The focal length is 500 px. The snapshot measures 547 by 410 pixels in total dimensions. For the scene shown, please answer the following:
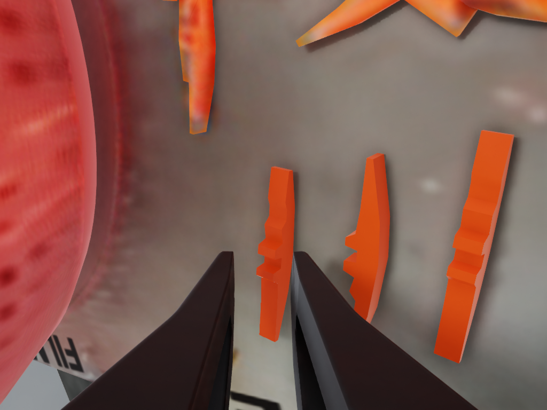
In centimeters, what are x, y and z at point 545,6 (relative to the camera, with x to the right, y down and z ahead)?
(4.4, -3.2, 8.1)

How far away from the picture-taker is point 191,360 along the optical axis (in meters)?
0.067

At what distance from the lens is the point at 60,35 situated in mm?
121

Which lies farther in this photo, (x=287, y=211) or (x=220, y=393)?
(x=287, y=211)

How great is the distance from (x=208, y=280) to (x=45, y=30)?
7.2 cm

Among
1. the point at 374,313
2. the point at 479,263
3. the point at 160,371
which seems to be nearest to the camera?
the point at 160,371

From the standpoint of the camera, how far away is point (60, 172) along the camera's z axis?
0.405 ft

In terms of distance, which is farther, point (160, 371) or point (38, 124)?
point (38, 124)

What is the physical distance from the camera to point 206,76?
0.425ft

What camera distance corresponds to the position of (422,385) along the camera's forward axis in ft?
0.204

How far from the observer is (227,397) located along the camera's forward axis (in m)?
0.102

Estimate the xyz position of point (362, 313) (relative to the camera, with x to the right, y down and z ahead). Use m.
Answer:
(0.021, 0.026, 0.117)

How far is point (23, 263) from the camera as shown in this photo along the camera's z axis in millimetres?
116

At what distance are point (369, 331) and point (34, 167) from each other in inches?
3.29

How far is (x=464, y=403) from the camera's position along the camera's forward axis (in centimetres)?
5.9

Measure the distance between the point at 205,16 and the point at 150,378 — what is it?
9.3cm

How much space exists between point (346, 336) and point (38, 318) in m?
0.097
